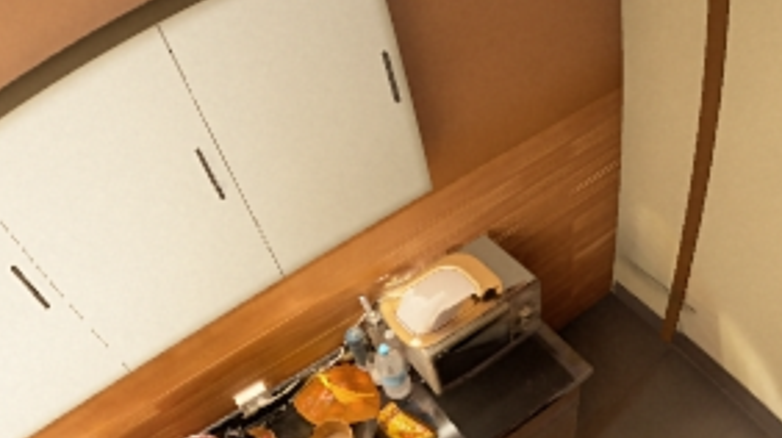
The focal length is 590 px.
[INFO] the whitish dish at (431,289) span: 0.28 metres
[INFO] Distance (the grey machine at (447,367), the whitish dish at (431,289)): 0.26 metres
